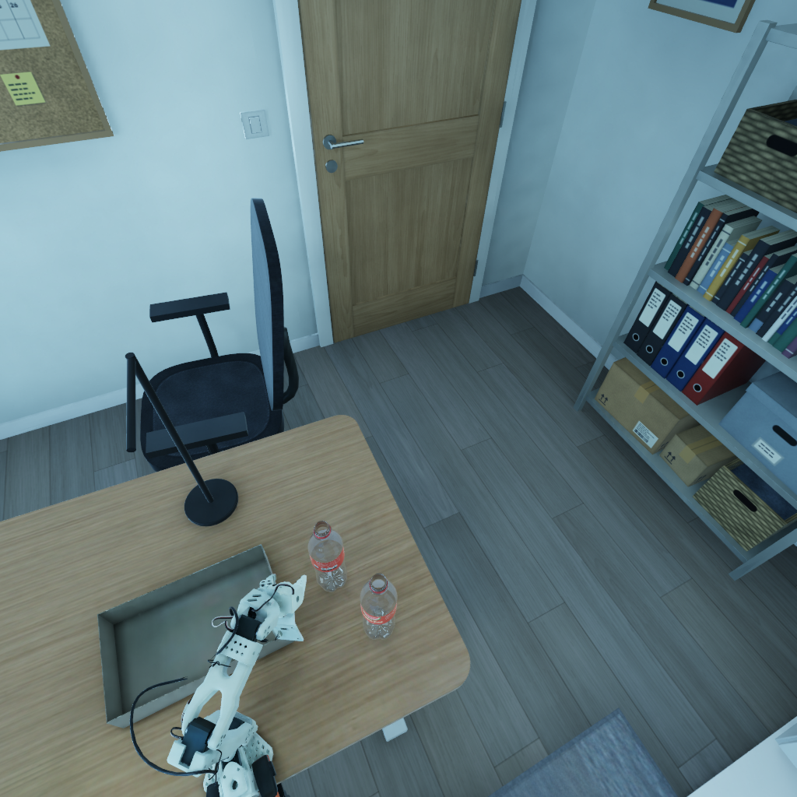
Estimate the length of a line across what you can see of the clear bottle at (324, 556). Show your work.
Actual size ≈ 6.2 cm
Opposite edges: (311, 560), (344, 551)
Apparent size = √((344 − 311)² + (560 − 551)²) = 34 px
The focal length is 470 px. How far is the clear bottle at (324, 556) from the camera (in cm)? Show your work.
Distance from the camera = focal length × actual size / apparent size = 470 × 6.2 / 34 = 85.7 cm
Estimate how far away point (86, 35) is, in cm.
133.3
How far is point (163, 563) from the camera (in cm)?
100.9
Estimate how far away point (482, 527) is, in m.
1.879
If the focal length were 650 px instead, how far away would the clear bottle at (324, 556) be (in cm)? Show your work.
Distance from the camera = focal length × actual size / apparent size = 650 × 6.2 / 34 = 118.5 cm
